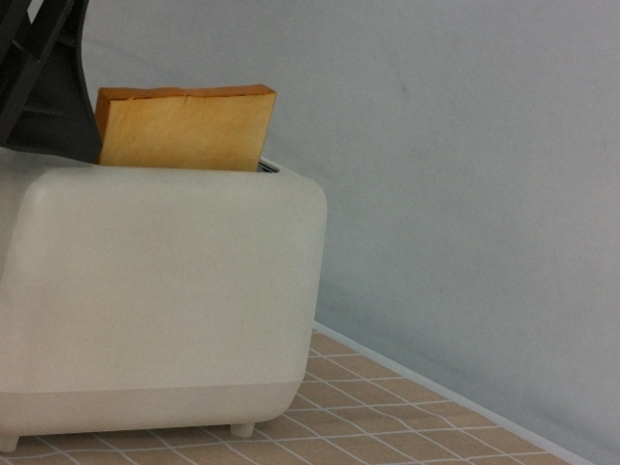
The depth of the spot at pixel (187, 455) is 1.26 m.
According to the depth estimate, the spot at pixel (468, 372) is 1.50 m from the camera.
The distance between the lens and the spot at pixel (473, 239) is 1.50 m.
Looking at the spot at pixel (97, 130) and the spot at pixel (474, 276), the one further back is the spot at pixel (474, 276).
